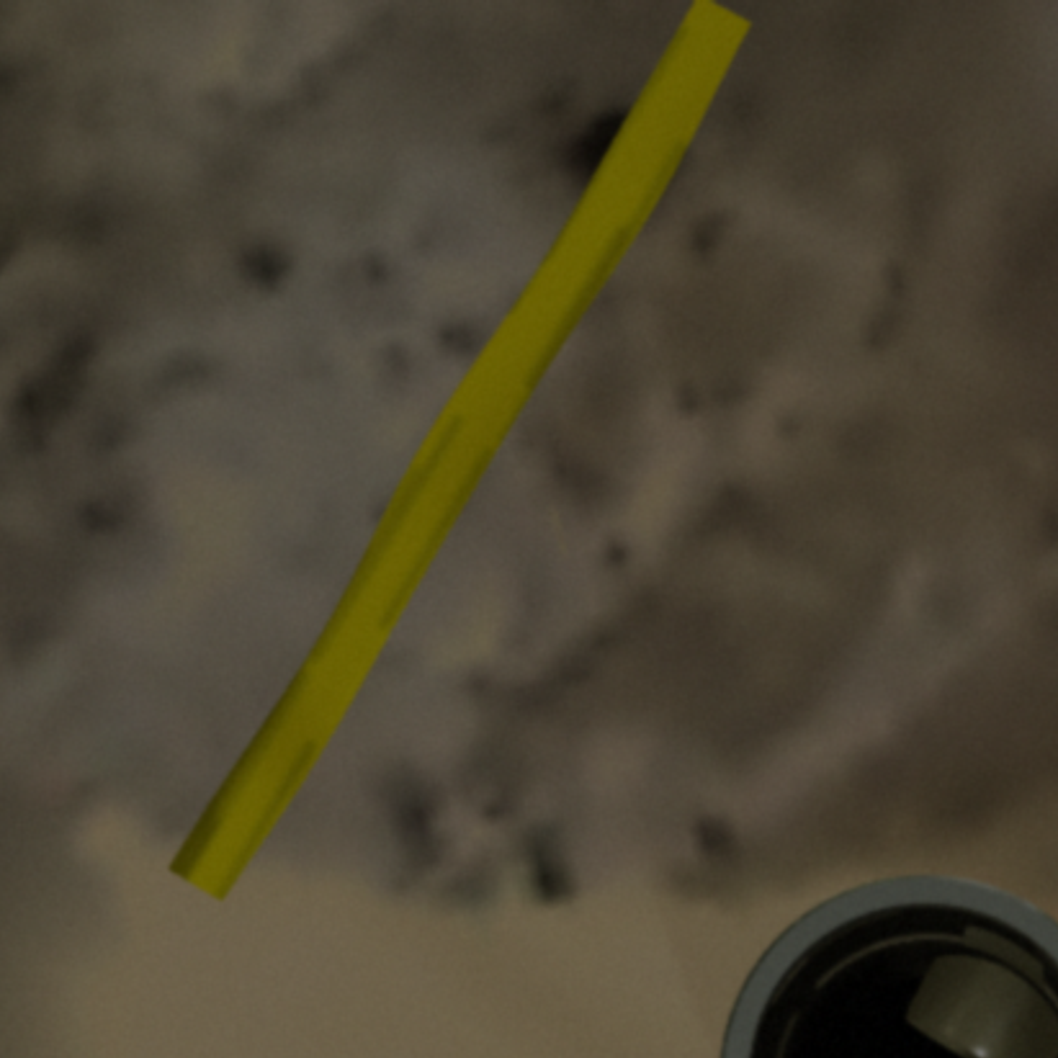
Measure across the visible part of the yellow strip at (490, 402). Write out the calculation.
Physical size: about 16.3 cm
Edge pixels: (195, 886), (730, 10)
Apparent size = sqrt((730 - 195)^2 + (886 - 10)^2) = 1026 px
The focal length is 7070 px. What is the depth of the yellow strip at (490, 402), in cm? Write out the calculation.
Depth = focal length * physical size / apparent size = 7070 * 16.3 / 1026 = 112.3 cm
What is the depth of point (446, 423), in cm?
112.2
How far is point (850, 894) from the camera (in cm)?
103.2
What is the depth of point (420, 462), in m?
1.121
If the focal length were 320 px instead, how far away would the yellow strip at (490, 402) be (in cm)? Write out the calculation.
Depth = focal length * physical size / apparent size = 320 * 16.3 / 1026 = 5.1 cm
